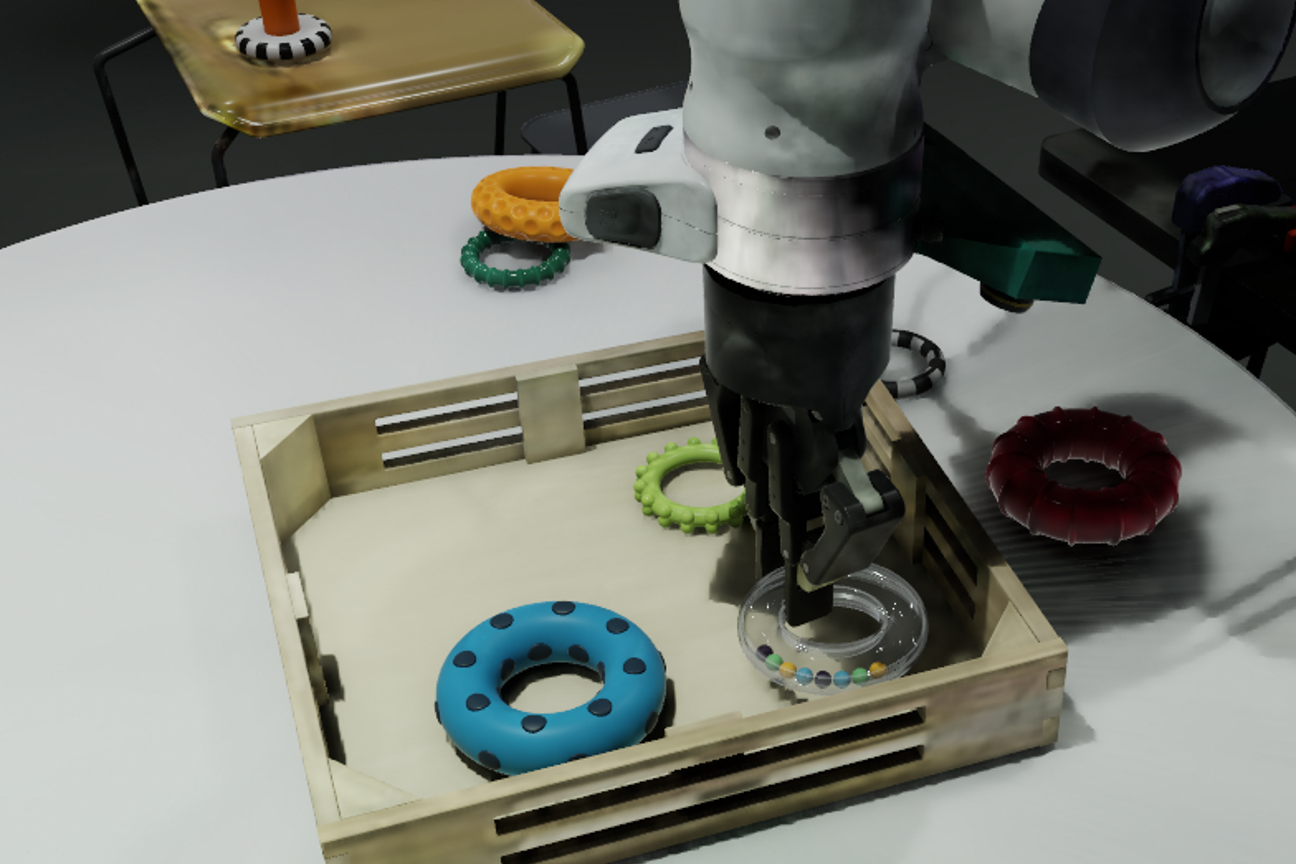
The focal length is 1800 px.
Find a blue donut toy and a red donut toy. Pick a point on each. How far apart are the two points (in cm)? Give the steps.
Blue donut toy: pixel (503, 653), depth ≈ 77.2 cm
Red donut toy: pixel (1154, 491), depth ≈ 86.4 cm
Difference across the image ≈ 30.4 cm
Depth difference = 86.4 − 77.2 = 9.2 cm
Straight-line distance = √(difference across the image² + depth difference²) = √(30.4² + 9.2²) = 31.8 cm
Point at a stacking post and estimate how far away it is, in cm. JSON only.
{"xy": [308, 32], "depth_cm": 202.3}
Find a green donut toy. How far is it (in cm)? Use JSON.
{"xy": [690, 517], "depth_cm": 86.2}
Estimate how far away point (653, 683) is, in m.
0.76
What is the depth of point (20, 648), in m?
0.81
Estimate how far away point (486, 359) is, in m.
0.99
